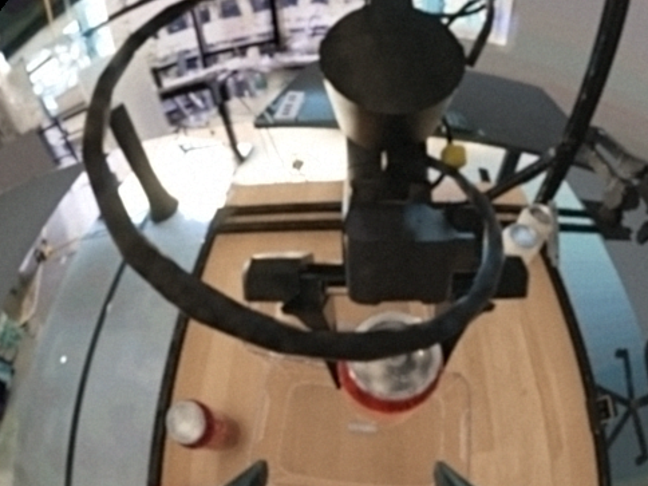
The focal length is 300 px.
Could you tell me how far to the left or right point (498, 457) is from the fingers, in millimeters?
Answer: 216 mm right
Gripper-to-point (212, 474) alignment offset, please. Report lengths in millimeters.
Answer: 214 mm left / 236 mm down
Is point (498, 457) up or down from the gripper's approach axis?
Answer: down
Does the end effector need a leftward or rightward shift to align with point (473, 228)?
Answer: right
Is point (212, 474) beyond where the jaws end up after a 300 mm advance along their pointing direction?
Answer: nope
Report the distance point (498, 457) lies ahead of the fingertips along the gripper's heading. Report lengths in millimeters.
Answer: 214 mm
